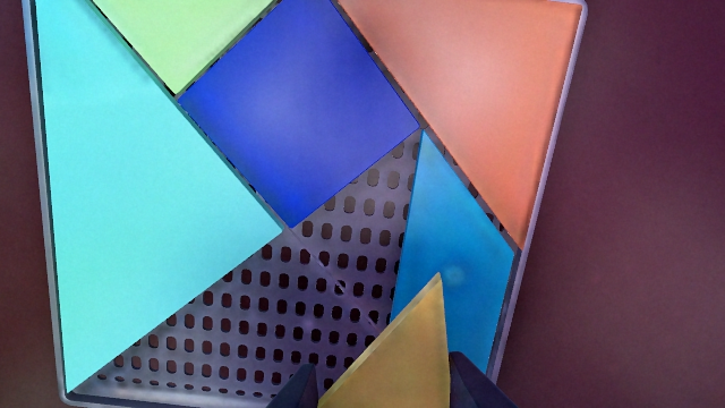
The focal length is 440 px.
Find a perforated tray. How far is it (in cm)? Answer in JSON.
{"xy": [97, 389], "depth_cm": 15.3}
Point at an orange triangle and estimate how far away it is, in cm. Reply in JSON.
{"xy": [465, 62], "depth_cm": 11.7}
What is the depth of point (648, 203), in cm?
13.2
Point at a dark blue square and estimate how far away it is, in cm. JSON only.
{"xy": [282, 94], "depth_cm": 12.0}
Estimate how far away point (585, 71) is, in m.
0.122
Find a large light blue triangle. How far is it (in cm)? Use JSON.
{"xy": [128, 173], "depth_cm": 12.7}
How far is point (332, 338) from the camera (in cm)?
14.7
